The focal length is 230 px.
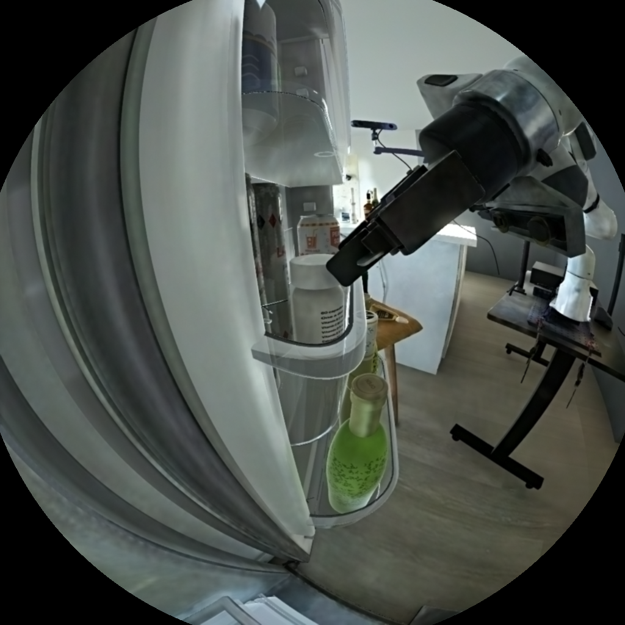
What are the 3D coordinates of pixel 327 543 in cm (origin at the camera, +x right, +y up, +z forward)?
(5.6, -86.9, 55.5)

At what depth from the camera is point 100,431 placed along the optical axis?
0.302 ft

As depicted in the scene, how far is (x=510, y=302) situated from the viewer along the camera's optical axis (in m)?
0.68

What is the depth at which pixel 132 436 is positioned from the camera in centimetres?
6.5

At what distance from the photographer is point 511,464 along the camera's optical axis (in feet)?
1.97

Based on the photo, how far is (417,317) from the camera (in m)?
1.34

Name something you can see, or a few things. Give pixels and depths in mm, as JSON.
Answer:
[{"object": "green bottle", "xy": [354, 481], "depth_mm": 183}]

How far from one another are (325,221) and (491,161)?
24.2cm

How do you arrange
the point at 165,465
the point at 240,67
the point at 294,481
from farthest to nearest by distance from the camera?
the point at 294,481
the point at 165,465
the point at 240,67

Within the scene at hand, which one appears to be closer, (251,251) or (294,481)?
(251,251)

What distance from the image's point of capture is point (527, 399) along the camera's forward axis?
973mm

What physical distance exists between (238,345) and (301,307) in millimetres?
106

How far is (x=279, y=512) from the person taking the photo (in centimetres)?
18.0

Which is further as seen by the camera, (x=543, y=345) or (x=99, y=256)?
(x=543, y=345)

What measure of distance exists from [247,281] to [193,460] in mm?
94

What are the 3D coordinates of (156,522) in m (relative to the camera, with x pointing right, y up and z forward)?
(-0.141, -0.190, 0.111)

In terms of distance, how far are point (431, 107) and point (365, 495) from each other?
42.0cm

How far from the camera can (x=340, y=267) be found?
0.15m
